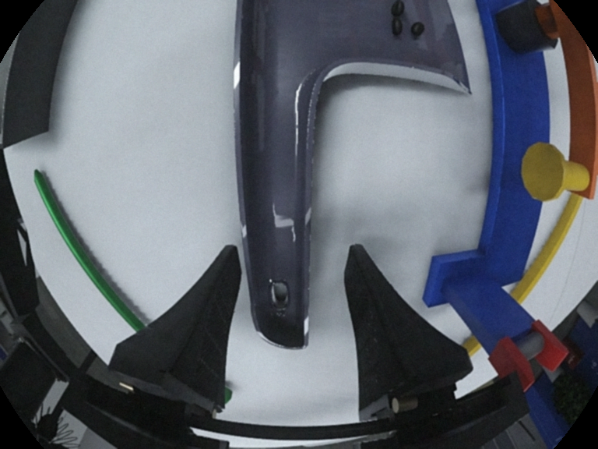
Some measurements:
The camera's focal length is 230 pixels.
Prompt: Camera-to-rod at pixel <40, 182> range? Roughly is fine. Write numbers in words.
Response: Nine centimetres

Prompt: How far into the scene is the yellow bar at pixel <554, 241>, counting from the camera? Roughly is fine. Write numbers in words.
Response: Twelve centimetres

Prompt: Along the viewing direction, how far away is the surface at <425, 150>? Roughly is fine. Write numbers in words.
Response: Eleven centimetres

